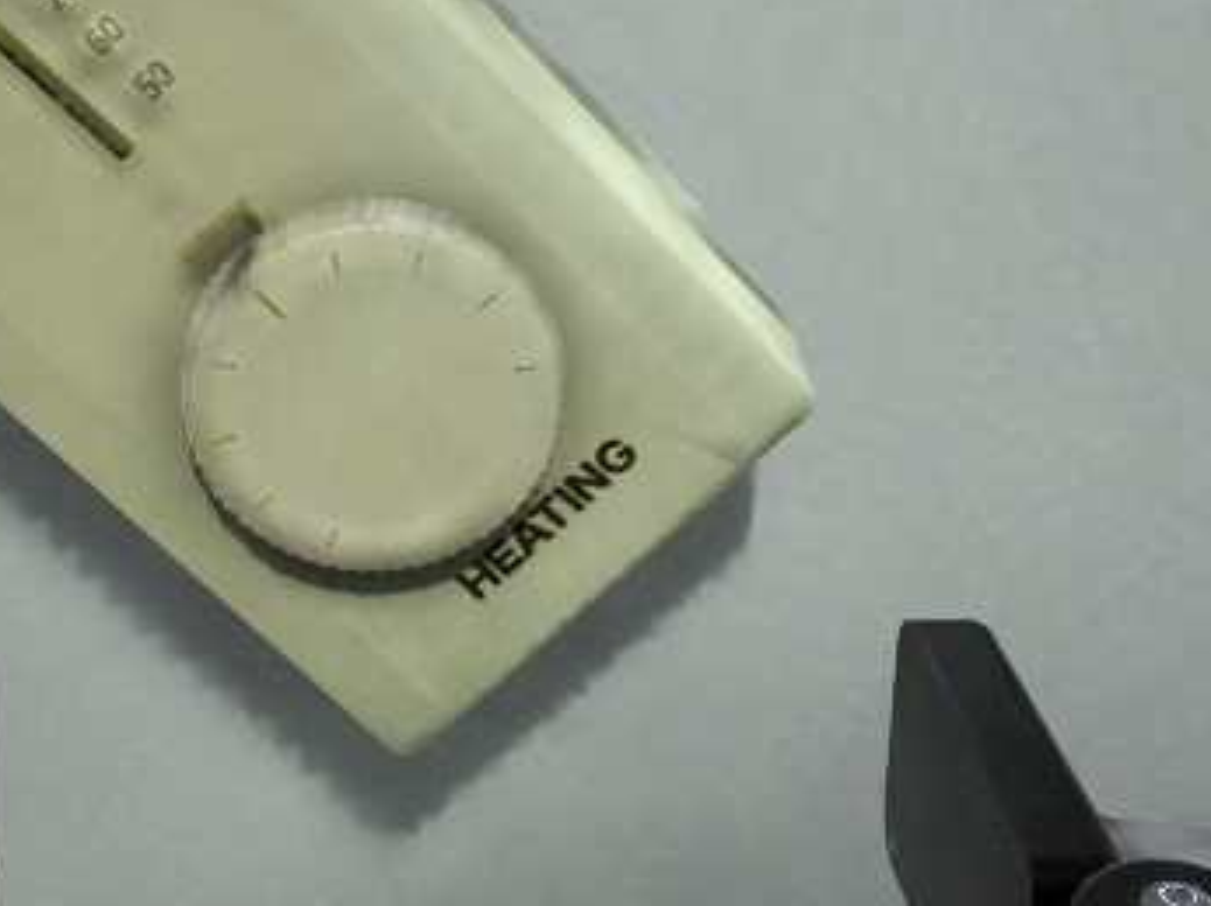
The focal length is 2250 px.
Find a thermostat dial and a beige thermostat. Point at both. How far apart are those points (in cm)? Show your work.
Thermostat dial: pixel (411, 425), depth ≈ 25.7 cm
Beige thermostat: pixel (253, 43), depth ≈ 24.9 cm
Offset across the image ≈ 4.6 cm
Depth offset = 25.7 - 24.9 = 0.8 cm
Straight-line distance = sqrt(offset across the image^2 + depth offset^2) = sqrt(4.6^2 + 0.8^2) = 4.7 cm
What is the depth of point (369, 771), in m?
0.326
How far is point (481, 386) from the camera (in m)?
0.255
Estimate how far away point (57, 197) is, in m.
0.255
